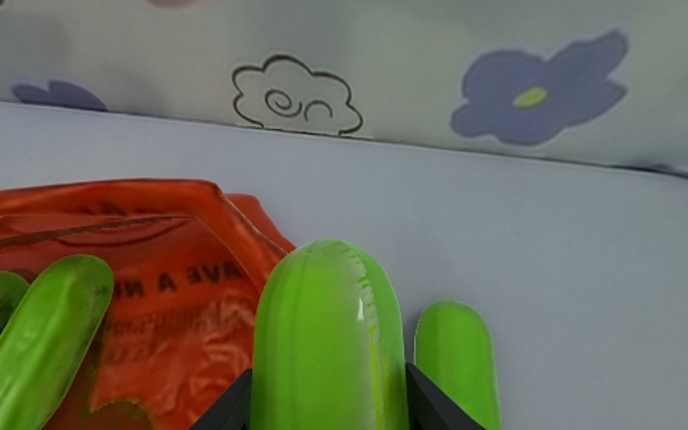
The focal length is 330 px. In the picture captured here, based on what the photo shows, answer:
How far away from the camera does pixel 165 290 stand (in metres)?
0.238

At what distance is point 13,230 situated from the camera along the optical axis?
0.560 ft

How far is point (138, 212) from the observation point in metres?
0.162

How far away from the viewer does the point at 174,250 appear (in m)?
0.251

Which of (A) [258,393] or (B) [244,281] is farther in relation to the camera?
(B) [244,281]

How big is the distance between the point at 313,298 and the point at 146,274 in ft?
0.671

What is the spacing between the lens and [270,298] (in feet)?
0.337

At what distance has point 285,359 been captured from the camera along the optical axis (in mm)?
89

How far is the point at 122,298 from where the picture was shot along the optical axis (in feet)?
0.766

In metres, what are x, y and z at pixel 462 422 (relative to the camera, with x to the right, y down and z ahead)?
(0.025, 0.045, 0.078)

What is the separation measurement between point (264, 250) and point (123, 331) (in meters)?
0.143

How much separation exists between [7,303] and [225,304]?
0.131m

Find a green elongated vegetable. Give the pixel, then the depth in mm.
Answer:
(356,404), 87 mm

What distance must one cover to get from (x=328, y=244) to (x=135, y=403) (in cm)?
19.3

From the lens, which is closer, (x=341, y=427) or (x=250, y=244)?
(x=341, y=427)

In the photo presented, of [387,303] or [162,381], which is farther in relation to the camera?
[162,381]

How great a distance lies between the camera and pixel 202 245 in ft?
0.834

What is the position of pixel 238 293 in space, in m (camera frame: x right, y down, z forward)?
(-0.078, 0.057, 0.241)
